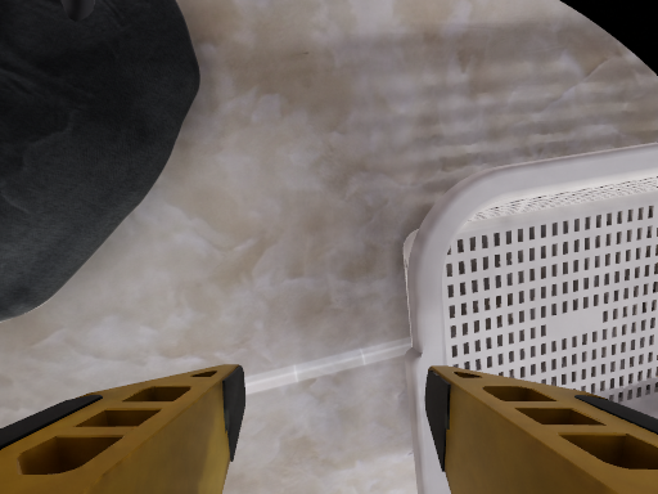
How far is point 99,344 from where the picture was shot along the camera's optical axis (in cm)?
19.9

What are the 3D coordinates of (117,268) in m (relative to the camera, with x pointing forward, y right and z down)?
(0.193, -0.129, 0.013)

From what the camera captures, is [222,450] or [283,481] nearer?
[222,450]

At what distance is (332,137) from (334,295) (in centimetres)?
10.5

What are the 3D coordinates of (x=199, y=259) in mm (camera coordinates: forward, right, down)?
(200, -82, 8)

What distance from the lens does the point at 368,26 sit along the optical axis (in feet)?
0.633

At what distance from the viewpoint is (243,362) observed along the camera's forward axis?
0.712 ft

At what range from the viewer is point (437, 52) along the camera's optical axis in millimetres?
203

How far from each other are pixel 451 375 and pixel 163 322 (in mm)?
185

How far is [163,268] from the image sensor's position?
197 millimetres

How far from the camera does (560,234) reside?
0.768 ft

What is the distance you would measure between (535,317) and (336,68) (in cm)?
23.0

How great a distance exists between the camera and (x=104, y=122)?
14.0 centimetres

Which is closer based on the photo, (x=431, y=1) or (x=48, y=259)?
(x=48, y=259)

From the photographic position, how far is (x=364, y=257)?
0.717 feet

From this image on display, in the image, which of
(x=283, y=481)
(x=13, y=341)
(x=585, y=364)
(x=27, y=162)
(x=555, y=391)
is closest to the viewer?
(x=555, y=391)

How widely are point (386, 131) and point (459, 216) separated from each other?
0.118 metres

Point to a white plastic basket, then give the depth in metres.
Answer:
(567, 182), 0.113 metres
